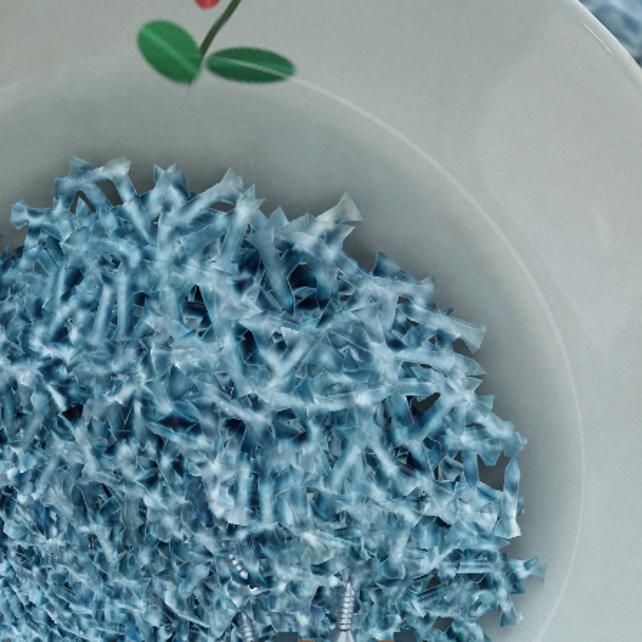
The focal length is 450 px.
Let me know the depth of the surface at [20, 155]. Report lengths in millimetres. about 63 mm
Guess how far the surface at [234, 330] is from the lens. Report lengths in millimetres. about 67 mm
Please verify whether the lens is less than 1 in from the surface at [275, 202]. no
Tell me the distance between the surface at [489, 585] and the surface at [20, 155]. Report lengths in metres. about 0.112 m
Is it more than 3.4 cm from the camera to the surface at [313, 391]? yes
